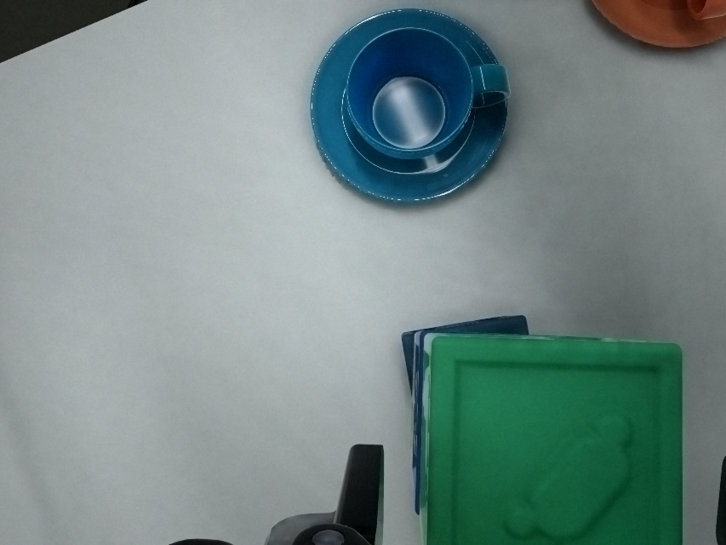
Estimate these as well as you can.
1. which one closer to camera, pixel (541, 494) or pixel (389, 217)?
pixel (541, 494)
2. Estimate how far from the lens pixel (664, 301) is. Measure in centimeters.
36.0
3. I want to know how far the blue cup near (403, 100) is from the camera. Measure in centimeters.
36.8
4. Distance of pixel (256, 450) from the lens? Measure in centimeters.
36.6
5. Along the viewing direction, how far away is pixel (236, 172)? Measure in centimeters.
37.7
